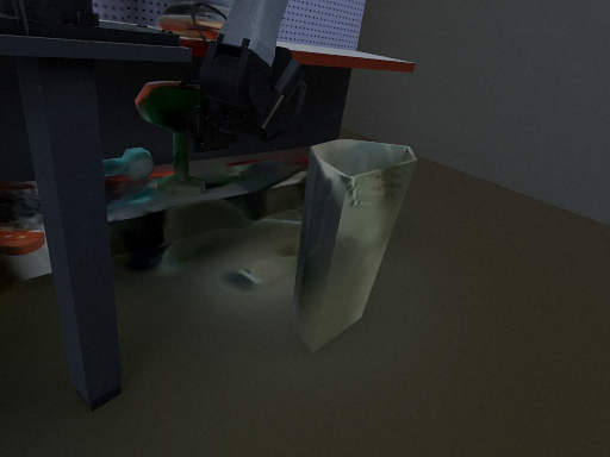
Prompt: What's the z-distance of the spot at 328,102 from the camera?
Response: 1356 mm.

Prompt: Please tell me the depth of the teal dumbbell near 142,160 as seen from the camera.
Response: 874 mm.

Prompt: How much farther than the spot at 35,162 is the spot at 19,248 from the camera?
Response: 246 mm.

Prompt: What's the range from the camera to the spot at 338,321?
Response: 638 mm.

